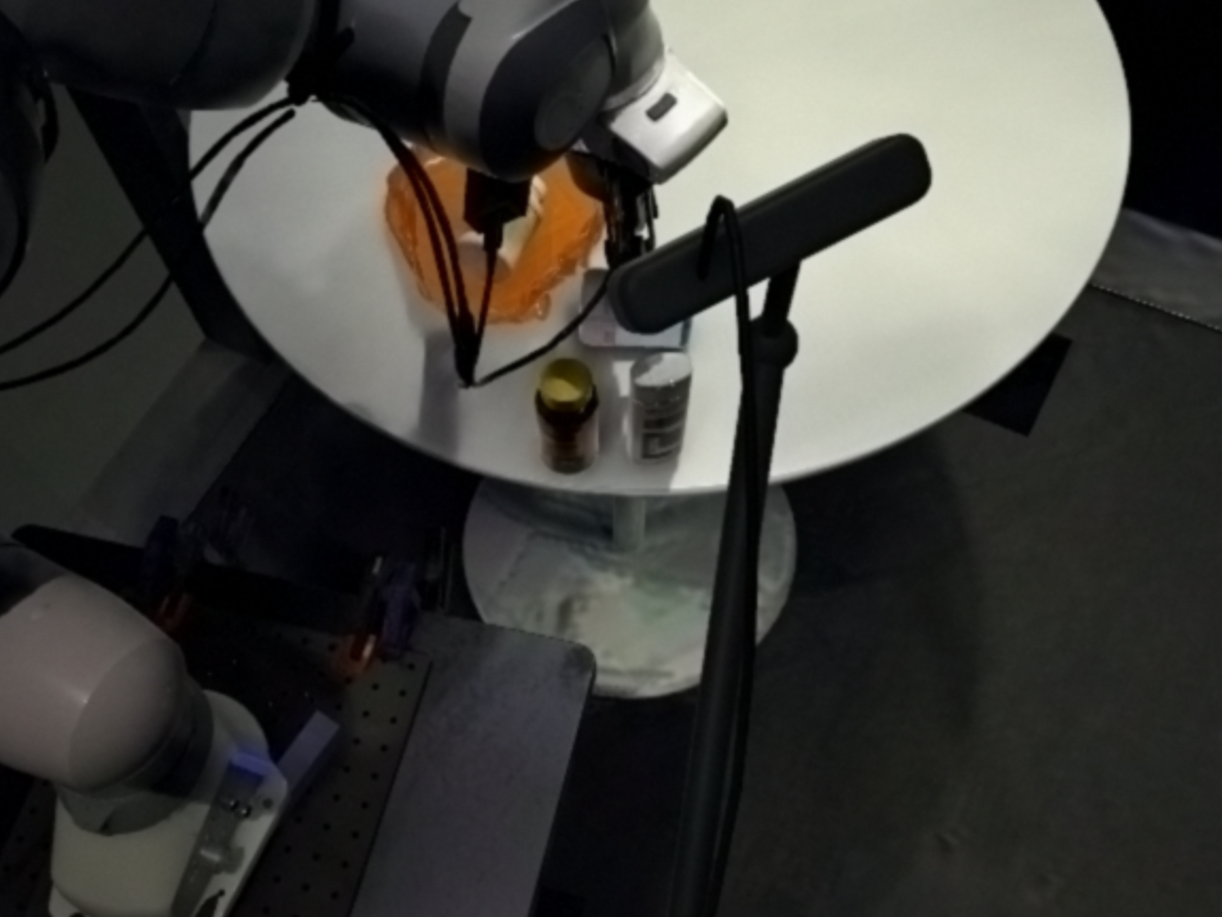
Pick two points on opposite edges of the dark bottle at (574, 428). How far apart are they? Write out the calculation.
Actual size ~ 4.9 cm
Edges: (536, 428), (598, 428)
Apparent size = 598 - 536 = 62 px
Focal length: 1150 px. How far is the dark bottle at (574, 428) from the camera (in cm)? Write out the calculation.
Depth = focal length * actual size / apparent size = 1150 * 4.9 / 62 = 90.9 cm
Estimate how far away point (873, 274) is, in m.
1.020
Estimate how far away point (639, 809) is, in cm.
190.6
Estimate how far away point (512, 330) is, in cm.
102.1
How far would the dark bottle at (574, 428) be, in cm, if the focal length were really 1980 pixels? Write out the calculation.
Depth = focal length * actual size / apparent size = 1980 * 4.9 / 62 = 156.5 cm
